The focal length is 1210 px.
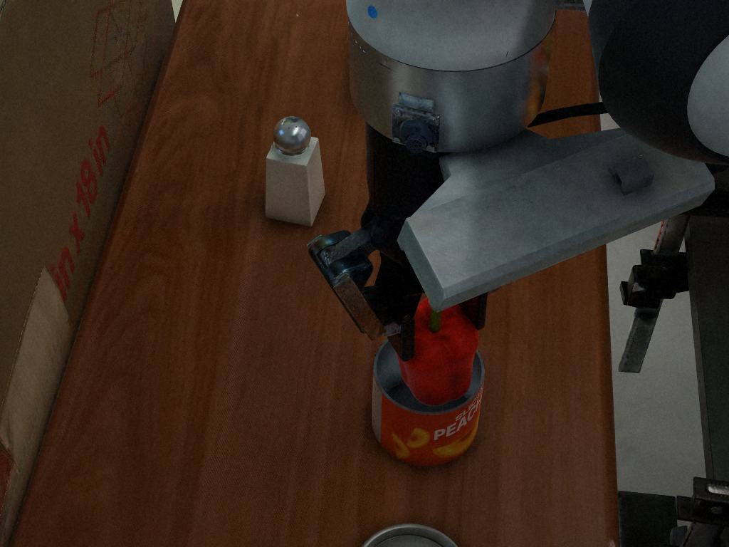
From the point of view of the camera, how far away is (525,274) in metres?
0.50

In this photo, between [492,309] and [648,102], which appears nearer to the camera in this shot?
[648,102]

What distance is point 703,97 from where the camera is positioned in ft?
1.28

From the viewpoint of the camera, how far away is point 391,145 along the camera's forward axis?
0.54m

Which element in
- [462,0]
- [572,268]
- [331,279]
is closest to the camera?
[462,0]

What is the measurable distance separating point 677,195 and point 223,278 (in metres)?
0.39

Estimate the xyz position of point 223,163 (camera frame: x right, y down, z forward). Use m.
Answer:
(-0.104, -0.081, 0.892)

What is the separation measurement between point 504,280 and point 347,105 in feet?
1.53

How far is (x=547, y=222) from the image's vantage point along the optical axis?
493mm

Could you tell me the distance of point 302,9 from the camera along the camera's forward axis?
101.2cm

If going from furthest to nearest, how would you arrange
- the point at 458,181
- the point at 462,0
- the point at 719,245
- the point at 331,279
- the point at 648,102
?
1. the point at 719,245
2. the point at 331,279
3. the point at 458,181
4. the point at 462,0
5. the point at 648,102

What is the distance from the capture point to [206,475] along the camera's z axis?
0.72 metres

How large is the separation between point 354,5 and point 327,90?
1.488ft

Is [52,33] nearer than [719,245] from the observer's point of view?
Yes

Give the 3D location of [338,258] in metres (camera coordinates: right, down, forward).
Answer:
(-0.013, -0.007, 0.586)

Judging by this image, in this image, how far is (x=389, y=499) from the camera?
709mm

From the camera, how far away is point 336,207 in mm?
863

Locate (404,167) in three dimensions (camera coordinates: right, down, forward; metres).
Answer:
(0.018, -0.047, 0.539)

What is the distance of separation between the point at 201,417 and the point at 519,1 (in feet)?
1.23

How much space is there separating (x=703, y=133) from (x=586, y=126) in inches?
20.71

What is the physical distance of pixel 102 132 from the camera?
0.91 m

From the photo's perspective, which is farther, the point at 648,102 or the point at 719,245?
the point at 719,245

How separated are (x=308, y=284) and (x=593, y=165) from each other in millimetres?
342
